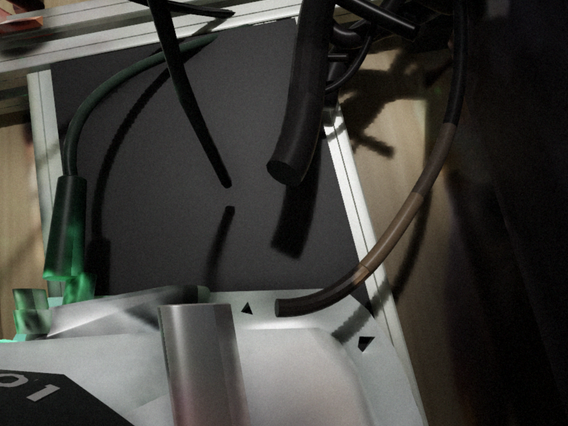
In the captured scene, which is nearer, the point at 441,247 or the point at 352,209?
the point at 352,209

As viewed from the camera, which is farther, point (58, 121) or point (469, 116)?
point (469, 116)

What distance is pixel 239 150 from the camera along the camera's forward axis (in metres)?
0.261

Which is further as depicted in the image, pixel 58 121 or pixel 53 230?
pixel 58 121

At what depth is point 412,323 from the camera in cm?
27.8

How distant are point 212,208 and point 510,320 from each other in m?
0.177

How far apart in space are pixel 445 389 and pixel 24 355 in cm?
21.0

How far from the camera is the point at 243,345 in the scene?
16.5cm

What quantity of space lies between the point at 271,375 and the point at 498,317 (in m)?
0.173

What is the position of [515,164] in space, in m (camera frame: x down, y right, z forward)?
(-0.025, 0.120, 0.258)

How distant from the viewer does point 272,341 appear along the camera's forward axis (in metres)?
0.170

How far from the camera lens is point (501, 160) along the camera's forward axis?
0.900 feet

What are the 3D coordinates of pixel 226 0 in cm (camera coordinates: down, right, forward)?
(-12.7, -3.5, 30.0)

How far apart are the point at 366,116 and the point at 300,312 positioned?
0.553 feet

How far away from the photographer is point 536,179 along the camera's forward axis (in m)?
0.238

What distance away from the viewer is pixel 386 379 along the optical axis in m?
0.223

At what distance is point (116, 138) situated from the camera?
263 mm
